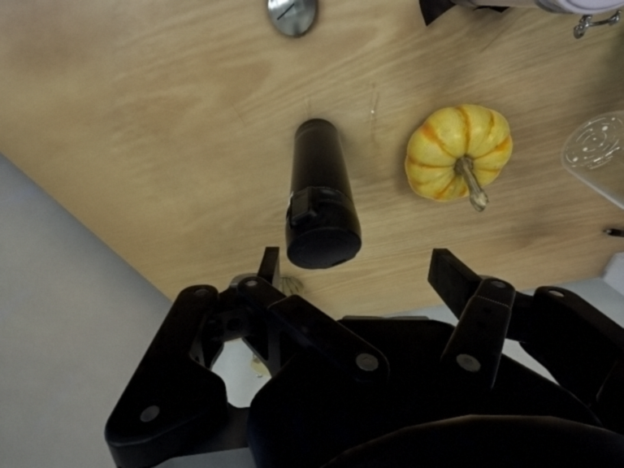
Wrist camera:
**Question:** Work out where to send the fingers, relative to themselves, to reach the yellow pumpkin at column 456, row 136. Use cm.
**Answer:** right 14.3, up 6.2 and forward 18.1

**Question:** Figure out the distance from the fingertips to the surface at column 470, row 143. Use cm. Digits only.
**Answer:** 25.0

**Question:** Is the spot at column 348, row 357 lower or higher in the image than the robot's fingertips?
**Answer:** lower

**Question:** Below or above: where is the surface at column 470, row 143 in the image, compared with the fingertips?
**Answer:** above

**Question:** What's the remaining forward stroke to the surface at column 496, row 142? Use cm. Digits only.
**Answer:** 18.2

